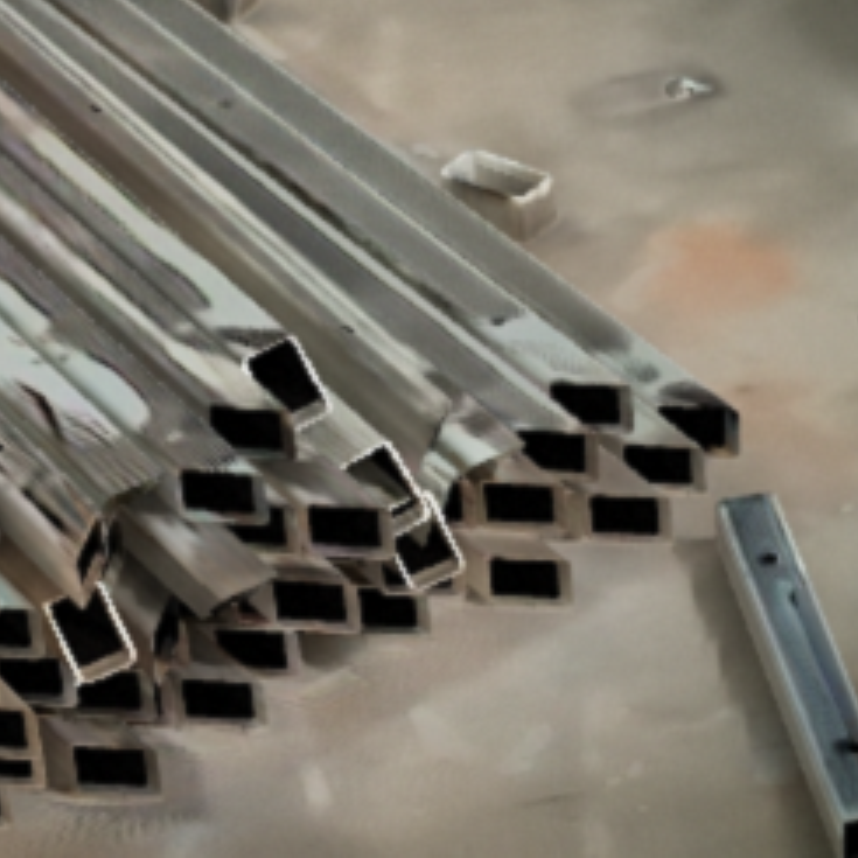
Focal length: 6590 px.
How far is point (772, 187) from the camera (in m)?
1.729
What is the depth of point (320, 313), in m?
1.590
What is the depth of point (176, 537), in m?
1.521
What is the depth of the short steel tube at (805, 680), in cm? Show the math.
Physical size ≈ 1.7 cm
Endpoints: (774, 692), (843, 666)
Size in the image = √((843 - 774)² + (692 - 666)²) = 74 px
Depth = focal length · physical size / size in the image = 6590 · 1.7 / 74 = 151.4 cm
